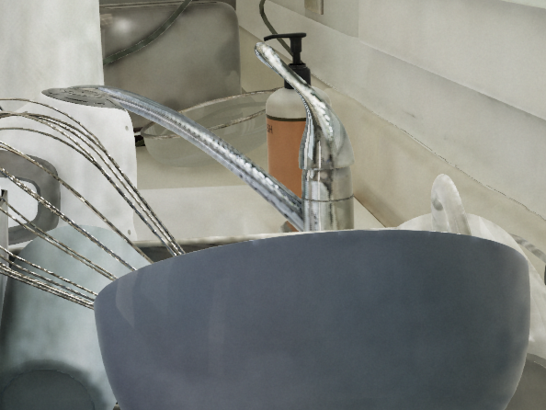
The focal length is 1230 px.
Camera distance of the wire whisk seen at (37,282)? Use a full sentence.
Relative to the camera, the wire whisk seen at (37,282) sits at a depth of 53.7 cm.

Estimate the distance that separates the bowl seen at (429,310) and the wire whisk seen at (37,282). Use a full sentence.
distance from the bowl seen at (429,310) to the wire whisk seen at (37,282) is roughly 20.2 cm

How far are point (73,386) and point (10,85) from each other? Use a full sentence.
The estimated distance from point (10,85) to point (73,386) is 80.8 cm.

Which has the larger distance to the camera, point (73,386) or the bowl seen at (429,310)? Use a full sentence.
Between the bowl seen at (429,310) and point (73,386), the one that lies farther from the camera is point (73,386).

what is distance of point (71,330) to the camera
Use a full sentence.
The scene depth at point (71,330) is 59.5 cm.

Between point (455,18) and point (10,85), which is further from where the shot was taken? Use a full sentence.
Between point (10,85) and point (455,18), the object deeper in the scene is point (10,85).

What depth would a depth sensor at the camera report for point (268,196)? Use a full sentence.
The distance between the lens and point (268,196) is 106.7 cm.

